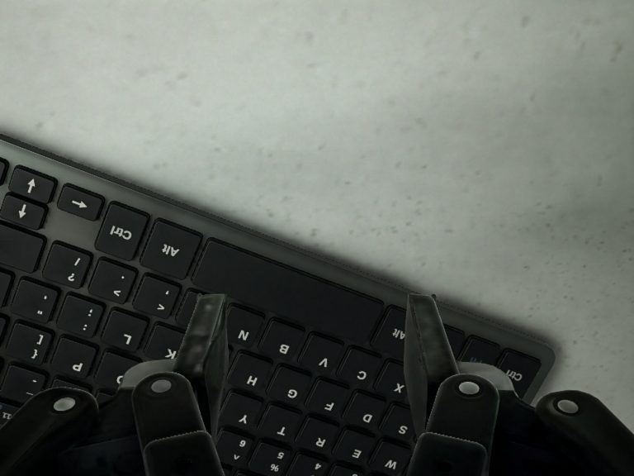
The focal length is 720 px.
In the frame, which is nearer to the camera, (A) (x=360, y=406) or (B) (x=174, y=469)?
(B) (x=174, y=469)

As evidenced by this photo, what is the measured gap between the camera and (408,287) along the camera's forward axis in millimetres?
315

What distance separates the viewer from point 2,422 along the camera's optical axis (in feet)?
0.99

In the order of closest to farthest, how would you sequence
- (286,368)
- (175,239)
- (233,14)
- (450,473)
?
(450,473), (233,14), (175,239), (286,368)

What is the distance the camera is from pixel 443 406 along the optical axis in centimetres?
14.1

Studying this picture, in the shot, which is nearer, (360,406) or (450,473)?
(450,473)

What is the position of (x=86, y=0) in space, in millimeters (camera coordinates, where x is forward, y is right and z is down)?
(257, -83, -85)

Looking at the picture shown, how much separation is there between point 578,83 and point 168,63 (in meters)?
0.16

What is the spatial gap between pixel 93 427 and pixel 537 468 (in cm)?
8.8

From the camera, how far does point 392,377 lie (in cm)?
31.7

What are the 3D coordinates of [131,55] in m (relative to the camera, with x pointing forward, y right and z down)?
(0.266, -0.069, -0.068)

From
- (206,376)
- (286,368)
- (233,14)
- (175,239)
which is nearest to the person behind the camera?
(206,376)

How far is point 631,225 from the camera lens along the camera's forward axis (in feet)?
1.02

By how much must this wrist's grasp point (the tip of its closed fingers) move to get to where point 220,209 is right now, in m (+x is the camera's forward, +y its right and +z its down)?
(0.099, -0.040, -0.035)

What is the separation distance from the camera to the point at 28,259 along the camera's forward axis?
0.921 feet

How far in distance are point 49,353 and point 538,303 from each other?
21.4 cm

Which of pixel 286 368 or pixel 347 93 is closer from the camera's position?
pixel 347 93

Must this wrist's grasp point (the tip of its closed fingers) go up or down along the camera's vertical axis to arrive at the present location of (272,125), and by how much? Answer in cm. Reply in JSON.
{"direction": "up", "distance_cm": 6.8}

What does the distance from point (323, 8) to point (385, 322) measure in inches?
5.18

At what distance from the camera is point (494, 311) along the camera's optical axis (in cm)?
32.4

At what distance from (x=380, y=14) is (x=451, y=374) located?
0.16 m

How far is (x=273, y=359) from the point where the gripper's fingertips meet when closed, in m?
0.12

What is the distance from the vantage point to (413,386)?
176 mm

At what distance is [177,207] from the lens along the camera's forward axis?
0.931 feet

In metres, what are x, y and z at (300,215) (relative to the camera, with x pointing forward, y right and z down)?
(0.297, -0.007, -0.009)

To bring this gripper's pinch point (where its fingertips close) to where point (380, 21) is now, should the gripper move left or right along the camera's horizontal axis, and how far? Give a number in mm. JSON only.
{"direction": "right", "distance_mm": 23}

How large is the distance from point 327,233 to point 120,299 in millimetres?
89
